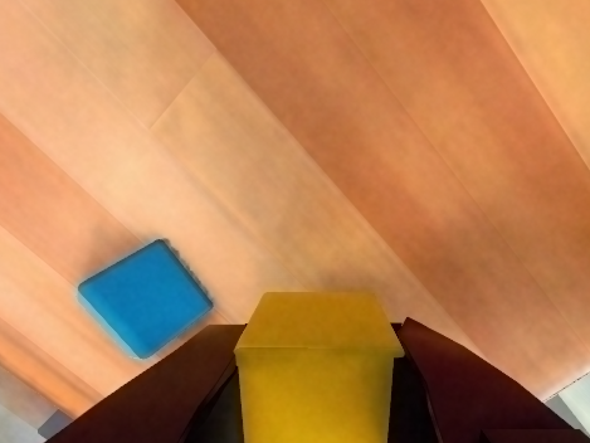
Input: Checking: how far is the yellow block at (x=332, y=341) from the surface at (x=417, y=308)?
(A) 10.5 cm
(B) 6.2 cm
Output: B
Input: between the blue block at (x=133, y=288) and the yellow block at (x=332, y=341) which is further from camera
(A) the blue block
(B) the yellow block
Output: A
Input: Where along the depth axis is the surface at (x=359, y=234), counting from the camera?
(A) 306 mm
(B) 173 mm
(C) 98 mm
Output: C
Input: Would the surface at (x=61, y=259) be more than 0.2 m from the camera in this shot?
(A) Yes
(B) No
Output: B
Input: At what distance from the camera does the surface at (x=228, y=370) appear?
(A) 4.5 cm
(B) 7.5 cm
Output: A
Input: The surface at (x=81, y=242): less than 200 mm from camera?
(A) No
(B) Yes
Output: B
